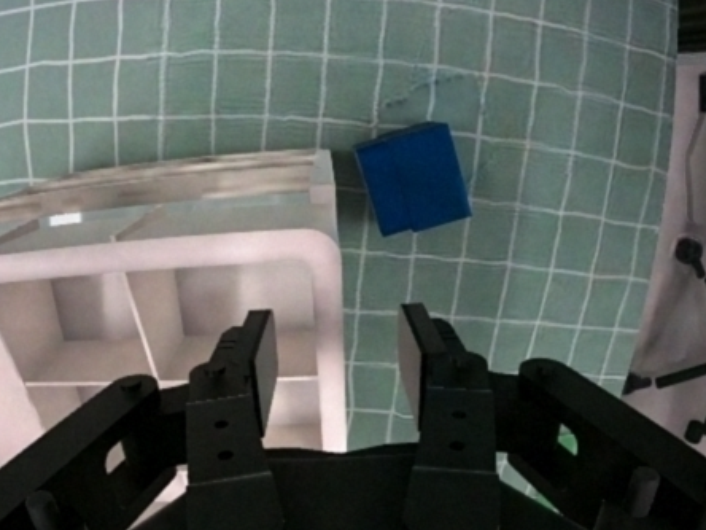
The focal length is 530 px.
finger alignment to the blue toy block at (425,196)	Right 6 cm, then up 2 cm
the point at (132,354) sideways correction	Left 8 cm
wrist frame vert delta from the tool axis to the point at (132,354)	Down 2 cm
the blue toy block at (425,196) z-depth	32 cm
